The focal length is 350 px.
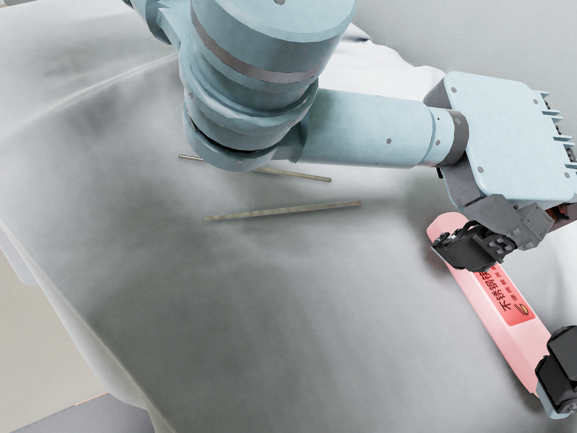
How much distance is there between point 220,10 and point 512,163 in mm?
231

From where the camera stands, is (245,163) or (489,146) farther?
(489,146)

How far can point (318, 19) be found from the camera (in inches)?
4.92

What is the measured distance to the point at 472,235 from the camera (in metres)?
0.265

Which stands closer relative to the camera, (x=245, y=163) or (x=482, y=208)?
(x=245, y=163)

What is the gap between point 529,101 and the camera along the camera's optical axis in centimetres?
29.1

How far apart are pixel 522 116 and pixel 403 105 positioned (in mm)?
119

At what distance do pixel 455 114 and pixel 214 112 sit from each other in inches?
6.93

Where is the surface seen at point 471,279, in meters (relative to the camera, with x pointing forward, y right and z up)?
(0.351, 0.181, -0.063)

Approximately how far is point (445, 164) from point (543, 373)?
0.167 m

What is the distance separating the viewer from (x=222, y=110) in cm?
15.6

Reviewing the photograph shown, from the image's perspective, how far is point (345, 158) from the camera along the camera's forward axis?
22.6 centimetres

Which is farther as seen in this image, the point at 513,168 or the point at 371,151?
the point at 513,168

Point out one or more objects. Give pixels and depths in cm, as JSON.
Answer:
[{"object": "metal chopstick", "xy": [239, 215], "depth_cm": 36.2}]

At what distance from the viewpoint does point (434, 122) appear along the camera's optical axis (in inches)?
9.36

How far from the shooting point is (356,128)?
8.44 inches

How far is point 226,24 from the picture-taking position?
0.120 meters

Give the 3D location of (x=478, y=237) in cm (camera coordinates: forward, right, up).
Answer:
(25.9, 13.8, -1.5)
